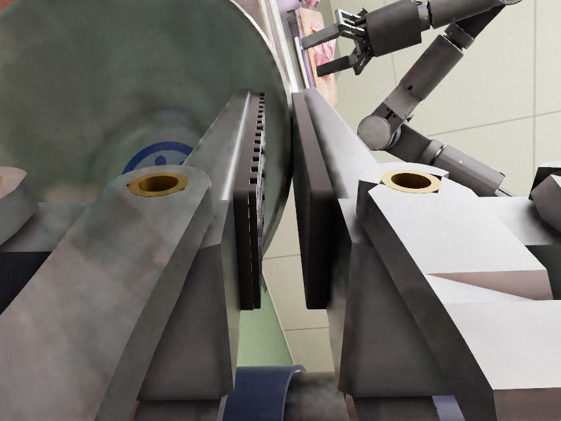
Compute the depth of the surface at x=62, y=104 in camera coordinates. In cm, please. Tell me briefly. 14.4 cm or so.
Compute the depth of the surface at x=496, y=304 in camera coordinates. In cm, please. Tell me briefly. 2.5 cm or so.
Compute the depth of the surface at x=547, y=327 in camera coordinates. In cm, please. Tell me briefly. 2.3 cm or so.
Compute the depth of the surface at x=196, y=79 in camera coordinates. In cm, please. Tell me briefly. 14.1 cm or so.
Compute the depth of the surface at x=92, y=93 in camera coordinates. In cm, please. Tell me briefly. 14.7 cm or so.
